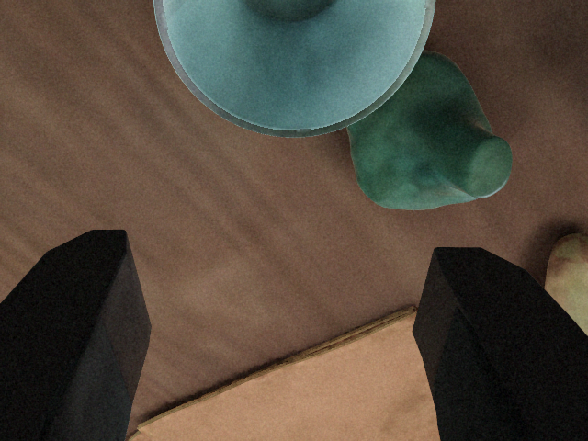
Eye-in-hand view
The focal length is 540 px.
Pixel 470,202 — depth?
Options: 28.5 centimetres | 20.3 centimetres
20.3 centimetres
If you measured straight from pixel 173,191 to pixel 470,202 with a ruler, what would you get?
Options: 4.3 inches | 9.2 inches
4.3 inches
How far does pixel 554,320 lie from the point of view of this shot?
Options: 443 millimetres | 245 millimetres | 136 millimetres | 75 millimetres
75 millimetres
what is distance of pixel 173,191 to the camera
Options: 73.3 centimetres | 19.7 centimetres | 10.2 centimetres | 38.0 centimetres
19.7 centimetres
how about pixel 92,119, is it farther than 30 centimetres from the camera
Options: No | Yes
No
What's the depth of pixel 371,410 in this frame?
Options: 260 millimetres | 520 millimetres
260 millimetres
